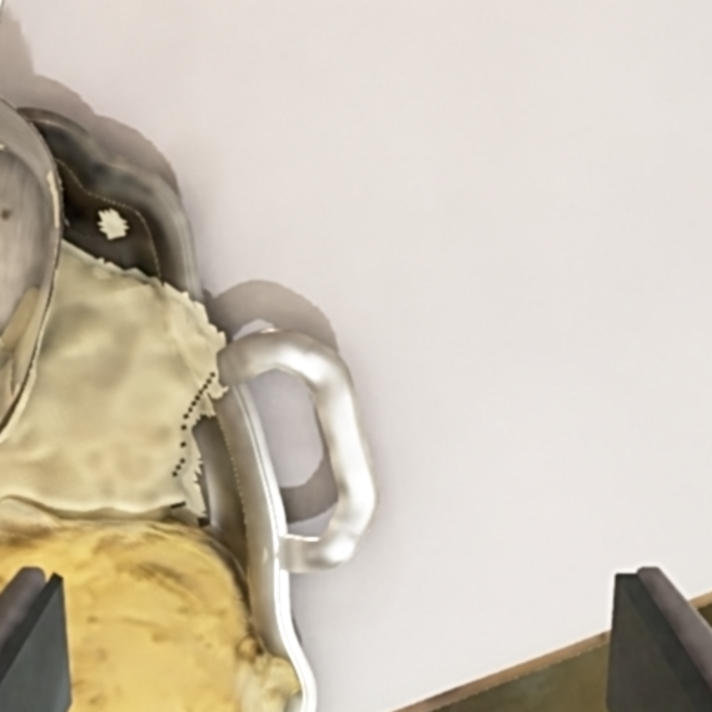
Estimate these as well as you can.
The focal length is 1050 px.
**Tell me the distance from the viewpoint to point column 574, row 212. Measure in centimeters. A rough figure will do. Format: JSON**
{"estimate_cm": 46}

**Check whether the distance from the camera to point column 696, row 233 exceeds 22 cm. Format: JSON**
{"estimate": true}

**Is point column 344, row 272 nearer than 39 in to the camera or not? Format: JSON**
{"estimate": true}

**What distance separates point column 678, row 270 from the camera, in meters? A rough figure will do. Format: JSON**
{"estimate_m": 0.46}

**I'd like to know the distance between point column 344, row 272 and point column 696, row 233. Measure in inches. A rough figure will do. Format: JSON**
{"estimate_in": 6}

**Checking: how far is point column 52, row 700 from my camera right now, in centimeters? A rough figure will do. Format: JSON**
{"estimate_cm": 14}

